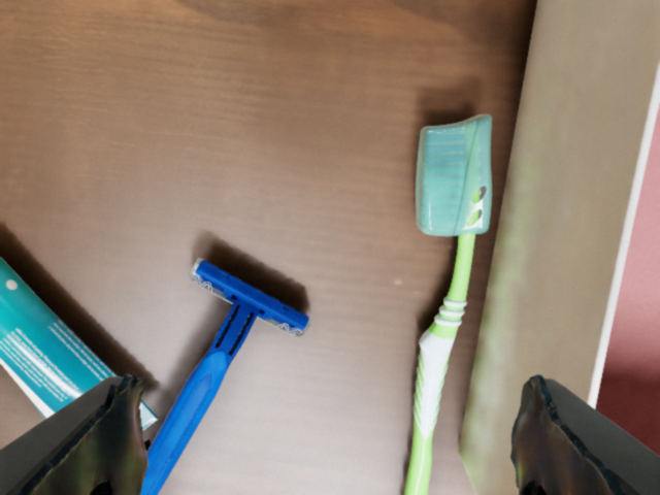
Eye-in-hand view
[request] What depth does the camera see the blue razor at (243, 312) at?
[reply] approx. 21.5 centimetres
[request] how far between the blue razor at (243, 312) and the spot at pixel (374, 326)
[reply] approx. 4.8 centimetres
[request] checking depth order, the spot at pixel (568, 456) or the spot at pixel (408, 151) nearer the camera?
[reply] the spot at pixel (568, 456)
[request] Work out how far the spot at pixel (401, 7) is from the camera's viewpoint.
[reply] approx. 21.1 centimetres
[request] From the camera, how far is the spot at pixel (374, 326)?
[reply] approx. 22.9 centimetres
[request] Please compute the straight-line distance between the spot at pixel (401, 7) and the spot at pixel (39, 203).
[reply] approx. 13.8 centimetres
[request] Estimate how far from the lens the spot at pixel (39, 203) is.
[reply] approx. 21.9 centimetres
